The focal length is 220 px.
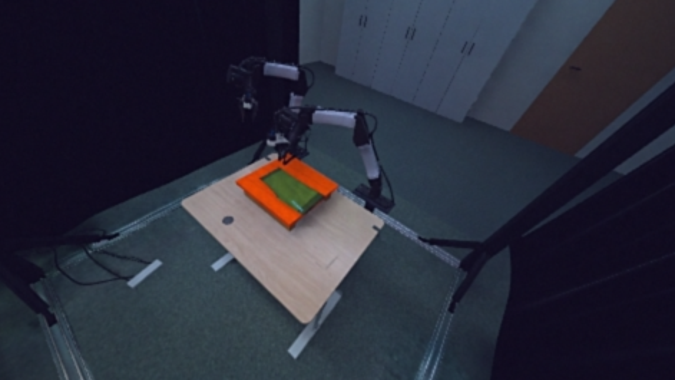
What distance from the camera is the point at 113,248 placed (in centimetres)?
135.5

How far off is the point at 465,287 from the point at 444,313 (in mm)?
223

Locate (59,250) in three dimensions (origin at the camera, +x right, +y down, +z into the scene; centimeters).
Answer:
(-183.1, 39.5, 128.6)

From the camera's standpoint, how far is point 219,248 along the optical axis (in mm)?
1492

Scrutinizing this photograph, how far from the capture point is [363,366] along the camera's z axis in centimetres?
117.0

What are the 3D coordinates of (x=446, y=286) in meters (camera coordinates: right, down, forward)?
(0.779, 0.703, 1.606)

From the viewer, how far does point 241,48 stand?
1.843m

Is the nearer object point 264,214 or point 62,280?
point 264,214

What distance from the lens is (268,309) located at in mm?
1279

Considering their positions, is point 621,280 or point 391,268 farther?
point 391,268

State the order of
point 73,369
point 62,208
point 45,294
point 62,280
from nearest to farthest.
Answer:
point 73,369, point 45,294, point 62,280, point 62,208

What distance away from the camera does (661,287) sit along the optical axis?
35.37 inches

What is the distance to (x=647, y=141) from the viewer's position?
0.902 metres

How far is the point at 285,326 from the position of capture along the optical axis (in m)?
1.233

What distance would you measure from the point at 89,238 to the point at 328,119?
66.61 inches

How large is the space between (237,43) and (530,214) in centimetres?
243.3

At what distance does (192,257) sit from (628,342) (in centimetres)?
216.9

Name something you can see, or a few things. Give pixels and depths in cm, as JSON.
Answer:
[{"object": "wooden platform", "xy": [262, 191], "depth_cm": 96.7}, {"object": "green cloth", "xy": [300, 195], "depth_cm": 97.5}]
